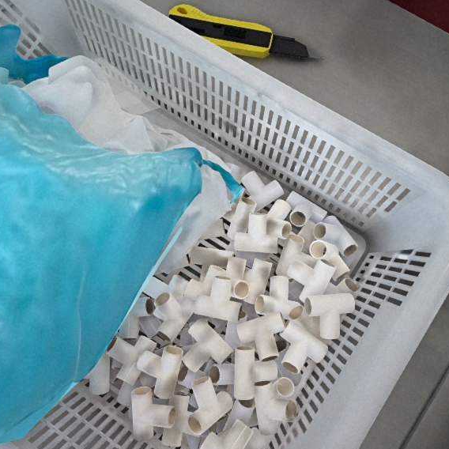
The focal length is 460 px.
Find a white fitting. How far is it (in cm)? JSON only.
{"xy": [261, 240], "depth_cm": 45.2}
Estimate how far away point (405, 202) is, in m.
0.391
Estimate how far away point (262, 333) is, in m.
0.416
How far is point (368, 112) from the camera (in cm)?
51.6
